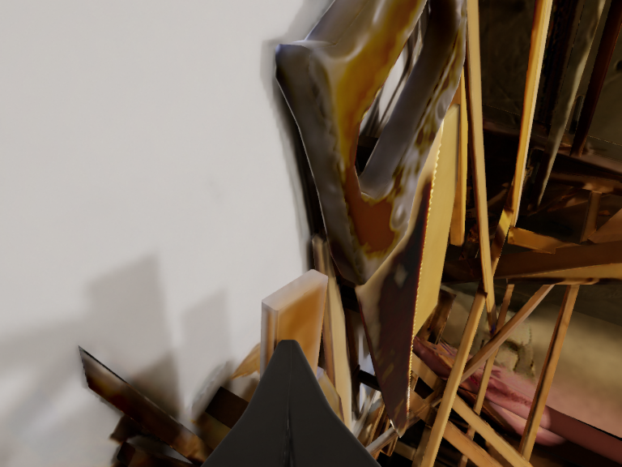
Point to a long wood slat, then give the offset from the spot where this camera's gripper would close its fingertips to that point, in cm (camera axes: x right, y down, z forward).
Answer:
(534, 54), offset (16.9, -16.3, 19.4)

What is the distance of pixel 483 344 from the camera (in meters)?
1.006

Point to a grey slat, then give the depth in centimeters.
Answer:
[556, 133], 43.1 centimeters

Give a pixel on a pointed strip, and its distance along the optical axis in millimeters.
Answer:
[121,392], 129 millimeters

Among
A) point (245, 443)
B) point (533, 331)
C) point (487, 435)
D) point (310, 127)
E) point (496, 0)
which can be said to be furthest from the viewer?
point (533, 331)

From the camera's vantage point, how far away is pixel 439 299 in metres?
0.605

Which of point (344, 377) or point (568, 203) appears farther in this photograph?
point (568, 203)

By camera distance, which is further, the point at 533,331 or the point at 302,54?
the point at 533,331

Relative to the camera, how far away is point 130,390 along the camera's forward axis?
0.132 metres

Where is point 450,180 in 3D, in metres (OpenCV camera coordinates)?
(0.110, -0.042, 0.324)

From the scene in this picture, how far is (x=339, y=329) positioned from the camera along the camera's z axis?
0.859 feet

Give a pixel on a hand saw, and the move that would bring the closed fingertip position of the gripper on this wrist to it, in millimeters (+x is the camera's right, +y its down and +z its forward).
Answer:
[342,94], offset (18, -86, 51)

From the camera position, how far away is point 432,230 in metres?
0.333

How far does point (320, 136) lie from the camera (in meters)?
0.164

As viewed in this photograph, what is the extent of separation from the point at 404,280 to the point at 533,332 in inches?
34.42

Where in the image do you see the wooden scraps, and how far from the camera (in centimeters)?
(430, 417), 45.0 centimeters

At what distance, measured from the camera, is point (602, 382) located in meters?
0.907

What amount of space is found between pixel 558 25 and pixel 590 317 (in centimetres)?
82.4

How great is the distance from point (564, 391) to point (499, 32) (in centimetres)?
82.8

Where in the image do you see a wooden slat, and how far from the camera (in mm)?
(473, 79), 258 mm

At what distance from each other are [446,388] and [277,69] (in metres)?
0.401

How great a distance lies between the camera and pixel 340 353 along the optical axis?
274 mm

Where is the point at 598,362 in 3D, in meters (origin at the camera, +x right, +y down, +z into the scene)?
(0.647, 0.289, 0.929)
